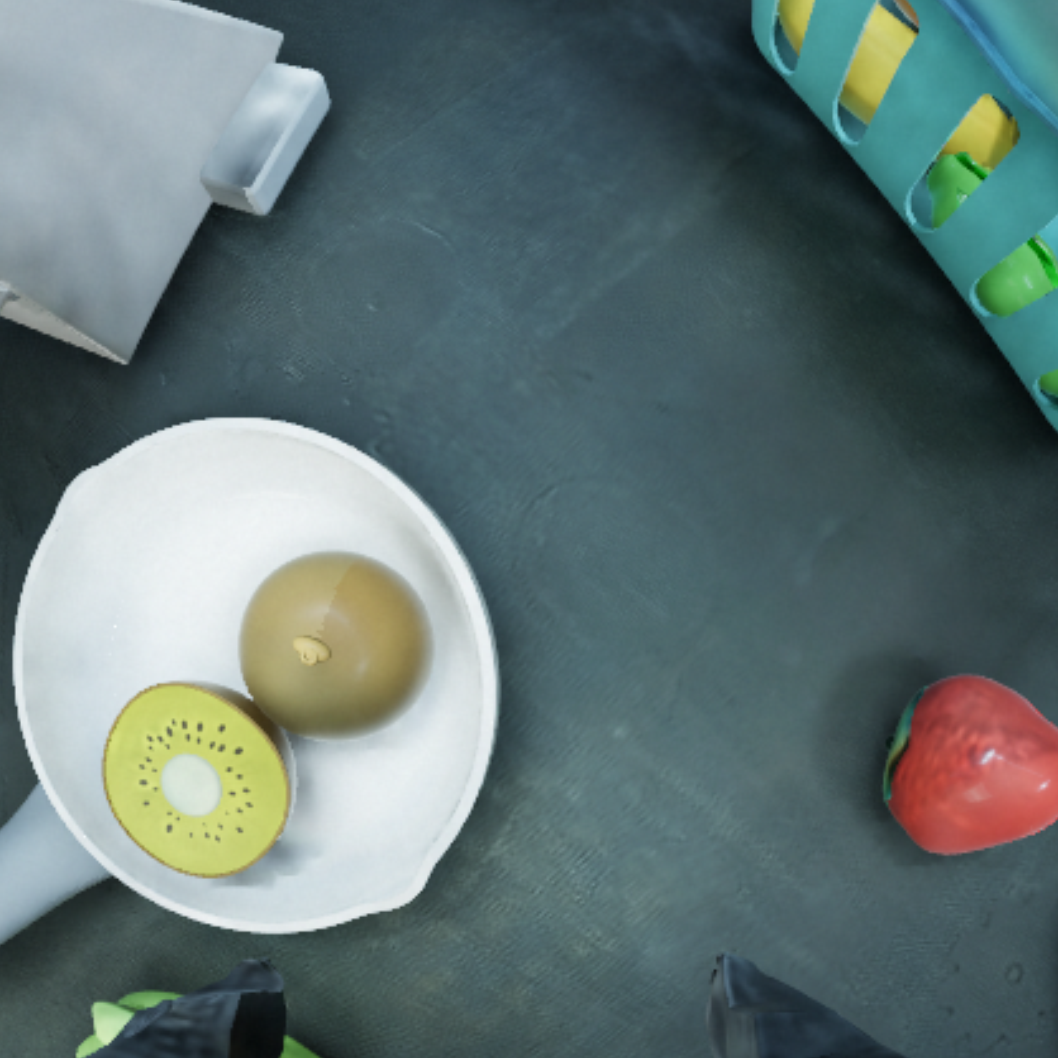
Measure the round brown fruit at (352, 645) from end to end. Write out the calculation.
Real size: about 4.5 cm
Edge pixels: (238, 645), (435, 645)
Size in pixels = 435 - 238 = 197 px
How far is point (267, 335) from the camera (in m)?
0.205
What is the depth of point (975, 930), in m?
0.181
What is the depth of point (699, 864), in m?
0.186
